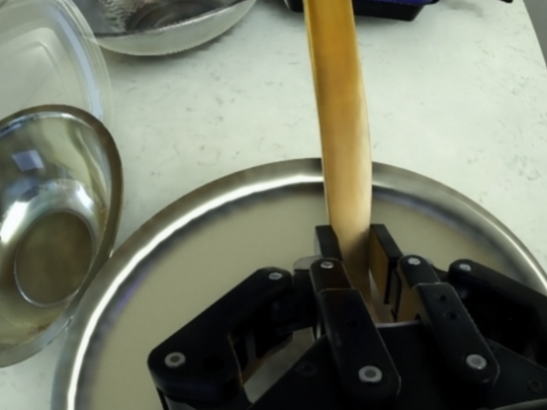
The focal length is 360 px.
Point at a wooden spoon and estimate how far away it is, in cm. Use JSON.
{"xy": [349, 194], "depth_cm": 16.8}
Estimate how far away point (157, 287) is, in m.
0.184
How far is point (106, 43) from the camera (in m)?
0.289
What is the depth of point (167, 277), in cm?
18.7
